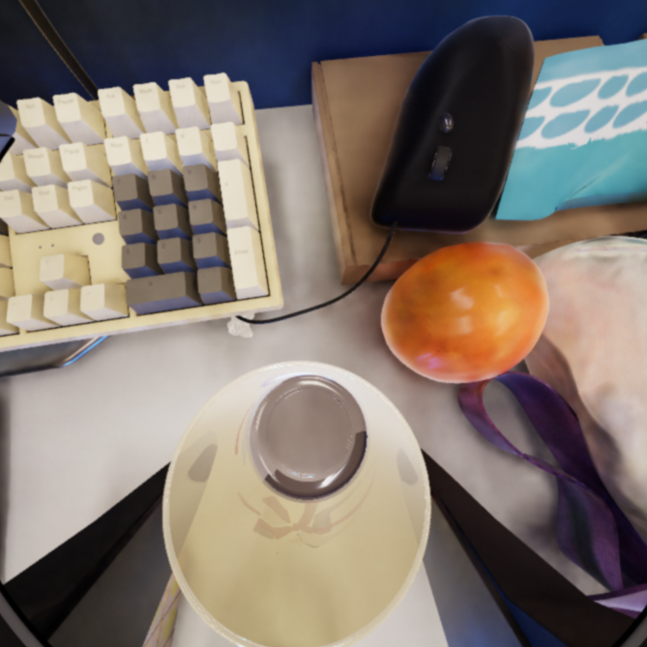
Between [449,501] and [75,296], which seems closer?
[449,501]

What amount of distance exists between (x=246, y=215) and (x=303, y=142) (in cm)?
12.1

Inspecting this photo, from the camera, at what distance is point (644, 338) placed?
0.306ft

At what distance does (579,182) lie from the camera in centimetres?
14.1

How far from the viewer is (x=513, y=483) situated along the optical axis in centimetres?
15.0

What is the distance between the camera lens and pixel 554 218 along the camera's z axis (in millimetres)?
158

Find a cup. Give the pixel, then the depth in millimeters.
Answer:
[316,550], 94 millimeters

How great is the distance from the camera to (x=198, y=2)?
154mm

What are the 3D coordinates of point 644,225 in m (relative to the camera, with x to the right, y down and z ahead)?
(0.204, -0.061, 0.158)

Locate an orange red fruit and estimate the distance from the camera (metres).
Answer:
[441, 337], 0.103 metres

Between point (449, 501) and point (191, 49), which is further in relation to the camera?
point (191, 49)

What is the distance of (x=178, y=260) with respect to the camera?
0.127m

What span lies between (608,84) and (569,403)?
0.157m

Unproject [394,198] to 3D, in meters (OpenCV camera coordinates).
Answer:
(0.038, -0.066, 0.132)

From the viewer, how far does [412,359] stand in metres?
0.120

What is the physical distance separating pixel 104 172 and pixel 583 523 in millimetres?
330

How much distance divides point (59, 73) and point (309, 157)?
181 mm

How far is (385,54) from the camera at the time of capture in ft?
0.630
